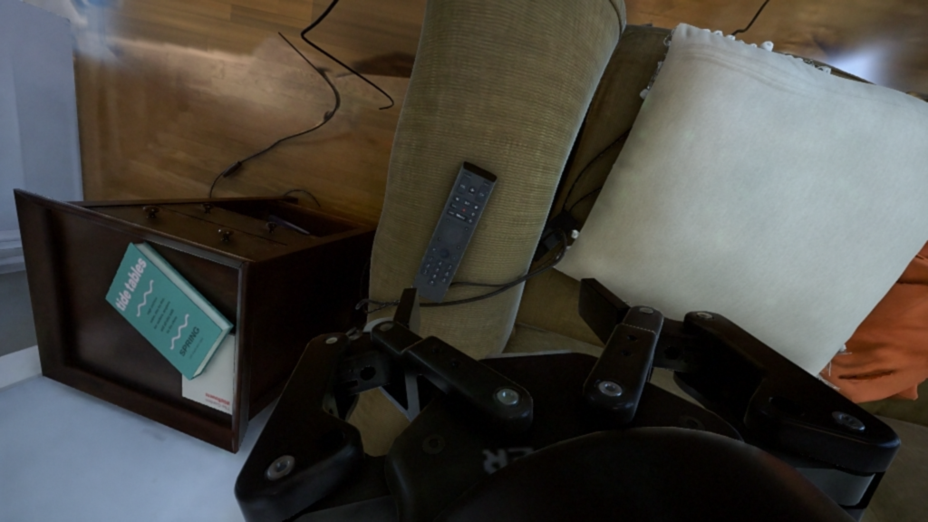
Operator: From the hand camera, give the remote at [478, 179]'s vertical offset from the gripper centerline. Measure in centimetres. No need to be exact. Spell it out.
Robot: Up: five centimetres.
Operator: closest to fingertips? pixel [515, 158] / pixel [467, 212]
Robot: Pixel [467, 212].
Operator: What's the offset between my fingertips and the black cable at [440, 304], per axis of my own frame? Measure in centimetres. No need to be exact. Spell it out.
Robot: Left: four centimetres, then down: twelve centimetres, then forward: twenty-three centimetres.
